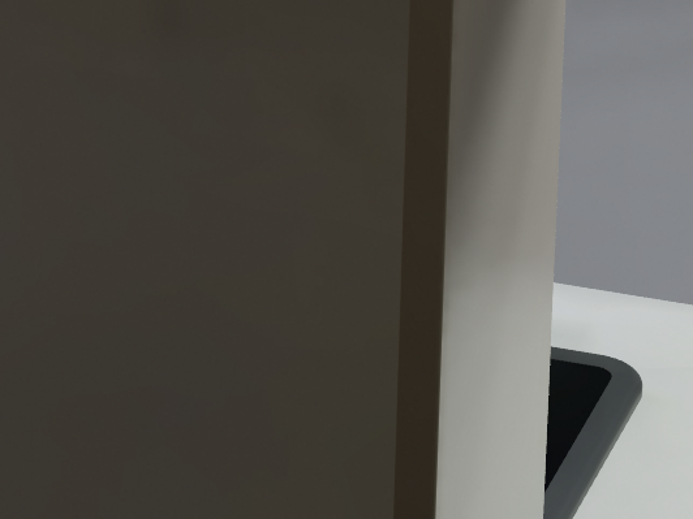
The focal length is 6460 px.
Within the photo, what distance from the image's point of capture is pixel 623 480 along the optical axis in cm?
157.4

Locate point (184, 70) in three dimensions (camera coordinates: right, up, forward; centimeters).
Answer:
(-3.4, 4.0, 135.4)

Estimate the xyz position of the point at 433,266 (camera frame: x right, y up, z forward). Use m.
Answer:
(0.018, -0.001, 1.336)

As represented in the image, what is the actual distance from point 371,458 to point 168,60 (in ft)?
0.325

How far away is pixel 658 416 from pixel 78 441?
9.52 inches

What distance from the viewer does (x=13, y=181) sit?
1379 millimetres

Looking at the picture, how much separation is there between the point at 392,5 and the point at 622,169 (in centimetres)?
66.3

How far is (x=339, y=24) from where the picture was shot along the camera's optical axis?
133.8cm

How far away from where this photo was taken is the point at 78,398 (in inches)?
55.06

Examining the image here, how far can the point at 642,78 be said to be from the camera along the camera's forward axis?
6.723 ft

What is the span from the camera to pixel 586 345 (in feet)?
5.369

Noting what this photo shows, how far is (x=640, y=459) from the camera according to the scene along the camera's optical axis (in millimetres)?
1584

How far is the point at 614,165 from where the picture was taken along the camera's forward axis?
199.3 centimetres

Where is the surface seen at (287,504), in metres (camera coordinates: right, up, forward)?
(-0.013, -0.053, 1.395)

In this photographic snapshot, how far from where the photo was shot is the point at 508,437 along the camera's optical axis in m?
1.418
